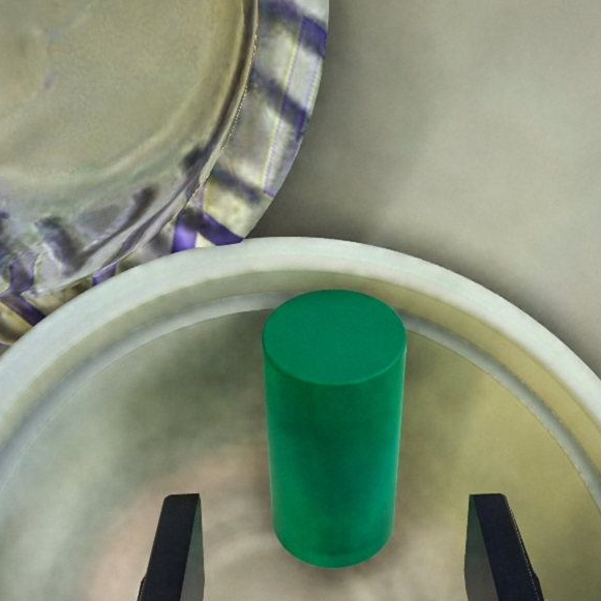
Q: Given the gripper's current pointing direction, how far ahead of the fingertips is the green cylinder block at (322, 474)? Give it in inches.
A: 0.9in
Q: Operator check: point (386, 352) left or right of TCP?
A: right
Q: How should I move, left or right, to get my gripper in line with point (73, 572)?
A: left
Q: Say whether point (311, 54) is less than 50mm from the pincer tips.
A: nope
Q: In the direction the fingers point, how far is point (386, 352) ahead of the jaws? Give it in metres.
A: 0.025m
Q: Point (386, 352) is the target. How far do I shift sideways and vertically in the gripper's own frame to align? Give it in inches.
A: right 0.4in, up 0.9in
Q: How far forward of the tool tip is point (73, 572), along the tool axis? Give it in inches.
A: 1.1in
